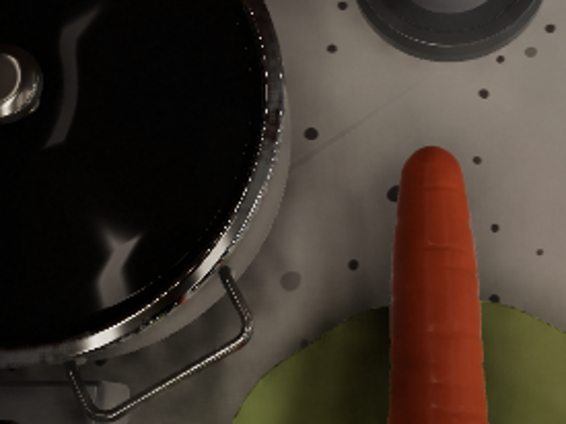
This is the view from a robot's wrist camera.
the point at (97,97) distance to camera: 17.6 centimeters.
the point at (365,270) to the point at (97,97) dist: 6.6 centimeters.
camera-to-point at (101,278) distance: 17.1 centimeters.
